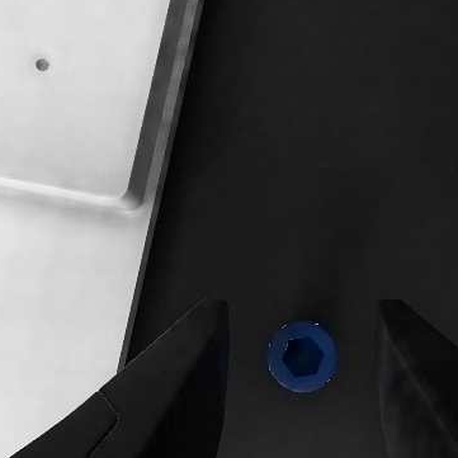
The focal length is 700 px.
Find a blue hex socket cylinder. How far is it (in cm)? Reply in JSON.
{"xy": [308, 350], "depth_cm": 13.1}
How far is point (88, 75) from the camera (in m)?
0.141
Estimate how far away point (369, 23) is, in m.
0.164
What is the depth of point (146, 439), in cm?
7.7
